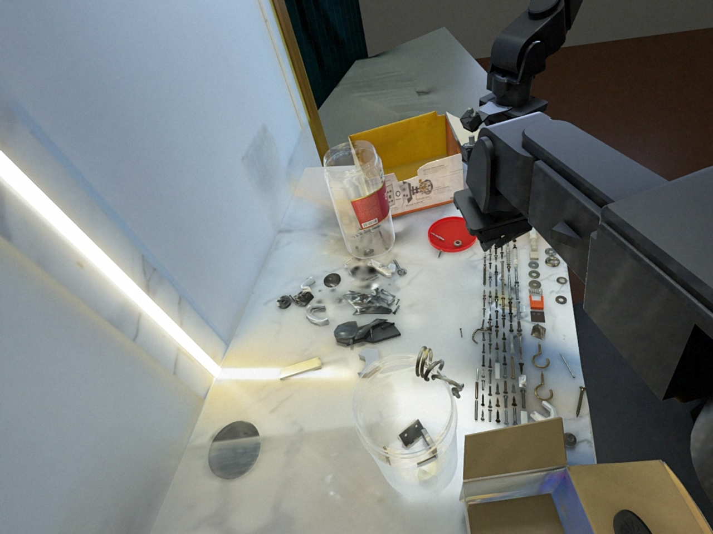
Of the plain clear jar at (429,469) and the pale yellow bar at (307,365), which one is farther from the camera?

The pale yellow bar, I'd say.

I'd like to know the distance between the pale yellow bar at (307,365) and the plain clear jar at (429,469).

The distance is about 31.2 centimeters.

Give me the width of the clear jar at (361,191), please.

It measures about 10.7 centimeters.

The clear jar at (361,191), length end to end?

I'd say 24.0 centimeters.

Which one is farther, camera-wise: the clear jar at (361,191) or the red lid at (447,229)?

The red lid is further.

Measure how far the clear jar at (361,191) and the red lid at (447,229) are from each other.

24.6 centimeters or so.

